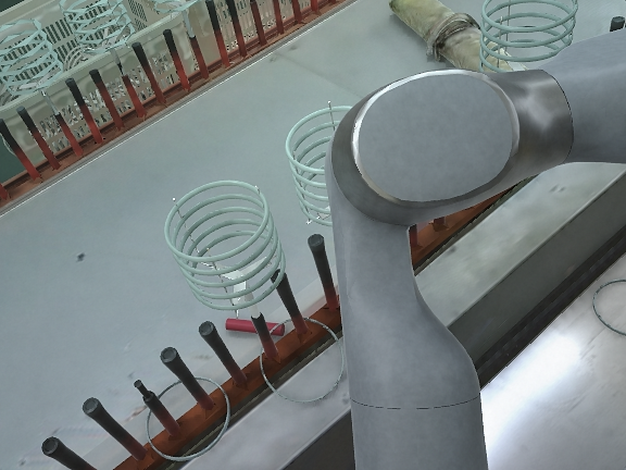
Give the depth of the red peg rack at [187, 425] relative to the camera. A rough figure will do.
Answer:
29 inches
How far is the coil at [506, 44] from me, looking through this camera? A rough figure will do.
Answer:
29 inches
How far apart are the spot at pixel [337, 8] and the red peg rack at [187, 425] in real space, point to point? A rough figure will do.
Answer:
41 inches
I'm wondering how far the spot at pixel [615, 93] is from the coil at [506, 44]. A rough figure will do.
Answer:
15 inches
How much further away from here is the spot at pixel [112, 66] than the spot at pixel [164, 434]? A rough figure will do.
Answer:
21 inches
How far would I have to move to get from the spot at pixel [112, 66] to the spot at pixel [437, 419] in a straight line? A rough figure will do.
Answer:
44 inches
Quick one: how much further out is the spot at pixel [337, 8] than the spot at pixel [395, 132]? A rough figure will do.
Answer:
41 inches
